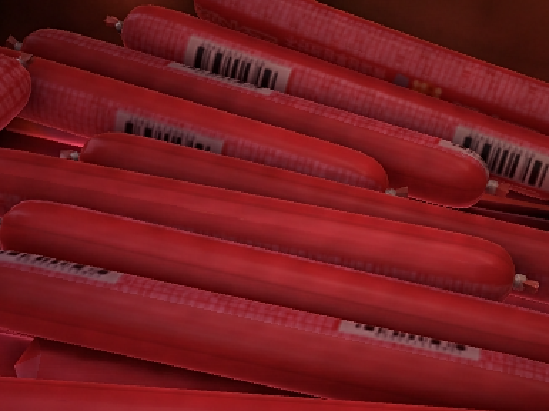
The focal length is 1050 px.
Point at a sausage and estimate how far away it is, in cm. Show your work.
Location: (77, 311)
Opposite edges: (267, 385), (284, 306)
Apparent size = sqrt((284 - 267)^2 + (385 - 306)^2) = 81 px
True size: about 1.7 cm
Distance = focal length * true size / apparent size = 1050 * 1.7 / 81 = 22.0 cm
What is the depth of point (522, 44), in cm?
31.8
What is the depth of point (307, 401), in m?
0.210
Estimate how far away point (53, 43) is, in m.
0.297
